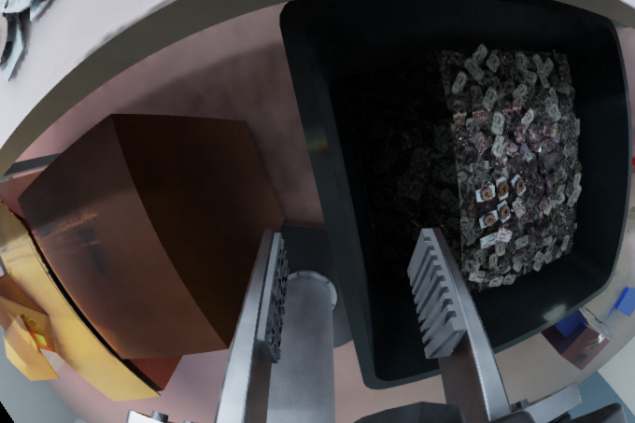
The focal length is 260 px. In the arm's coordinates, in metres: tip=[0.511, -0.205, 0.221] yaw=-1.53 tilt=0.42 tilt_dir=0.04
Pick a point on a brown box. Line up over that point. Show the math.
Brown box: pixel (113, 217)
Where the gripper would land: (337, 181)
Error right in the picture ~ -0.268 m
Error up in the picture ~ -0.041 m
Picture right, in the arm's axes = (cos(yaw), sin(yaw)) = (cos(-1.53), sin(-1.53)) = (0.041, -0.999)
Picture up, in the arm's axes = (-sin(yaw), cos(yaw)) = (0.999, 0.041)
Move = error right * picture right + error up * picture up = -0.268 * (0.041, -0.999) + (-0.041) * (0.999, 0.041) = (-0.052, 0.266) m
Target = tip + move = (0.511, -0.205) + (-0.052, 0.266) = (0.459, 0.061) m
Distance to move = sqrt((-0.052)**2 + 0.266**2) = 0.271 m
Already lined up (within 0.02 m)? 0.271 >= 0.02, so no
